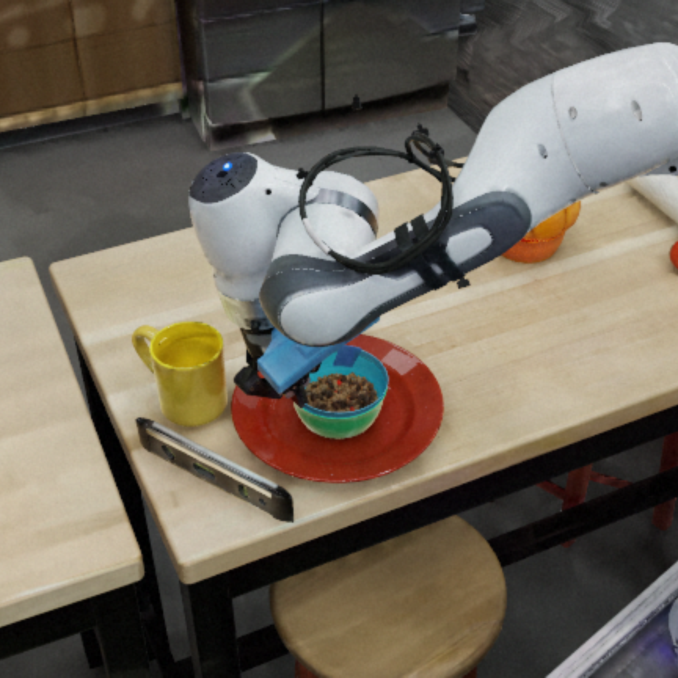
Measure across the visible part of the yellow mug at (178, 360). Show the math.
Real size ≈ 12.6 cm
Endpoints: (176, 323), (184, 426)
Size in pixels = √((184 - 176)² + (426 - 323)²) = 103 px
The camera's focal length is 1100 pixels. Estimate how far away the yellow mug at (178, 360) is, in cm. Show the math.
Distance from the camera = focal length · real size / size in pixels = 1100 · 12.6 / 103 = 134.6 cm
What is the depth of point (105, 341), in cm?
145.8
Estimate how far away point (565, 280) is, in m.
1.564
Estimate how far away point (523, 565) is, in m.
2.381
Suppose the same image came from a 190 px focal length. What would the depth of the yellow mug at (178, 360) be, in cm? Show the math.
Distance from the camera = focal length · real size / size in pixels = 190 · 12.6 / 103 = 23.2 cm
